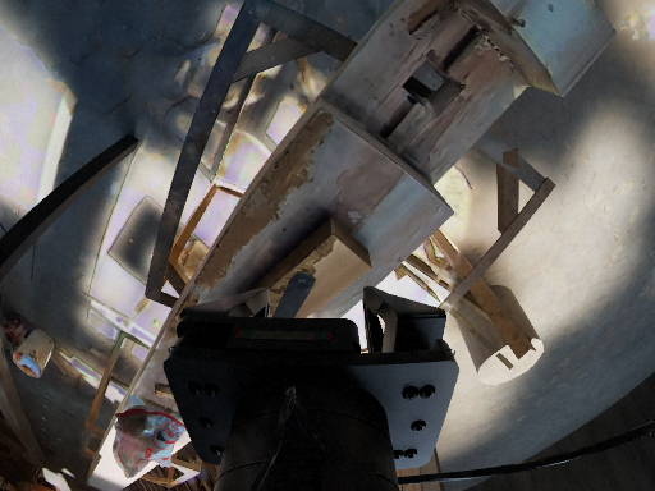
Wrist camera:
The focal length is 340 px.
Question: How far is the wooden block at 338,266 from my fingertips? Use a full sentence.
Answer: The wooden block at 338,266 lies roughly 12.8 cm from the fingertips.

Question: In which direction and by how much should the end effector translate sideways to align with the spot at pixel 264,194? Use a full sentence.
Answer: With respect to the gripper tips, the lateral displacement of the spot at pixel 264,194 is 5.4 cm left.

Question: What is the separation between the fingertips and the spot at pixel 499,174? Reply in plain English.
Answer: Straight-line range from the fingertips to the spot at pixel 499,174: 41.2 cm.

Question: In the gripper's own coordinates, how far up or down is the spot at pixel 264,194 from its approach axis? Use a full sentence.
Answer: For the arm to point straight at the spot at pixel 264,194, its up/down shift in the gripper's own frame is 3.7 cm up.

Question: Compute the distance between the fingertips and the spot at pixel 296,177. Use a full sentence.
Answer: The spot at pixel 296,177 lies roughly 14.4 cm from the fingertips.

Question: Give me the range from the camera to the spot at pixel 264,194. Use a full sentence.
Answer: Along the camera's viewing axis, the spot at pixel 264,194 is 31.9 cm out.

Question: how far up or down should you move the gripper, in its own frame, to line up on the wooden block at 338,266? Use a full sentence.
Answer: The up/down offset of the wooden block at 338,266 from the tool axis, in the tool frame, is 3.3 cm down.

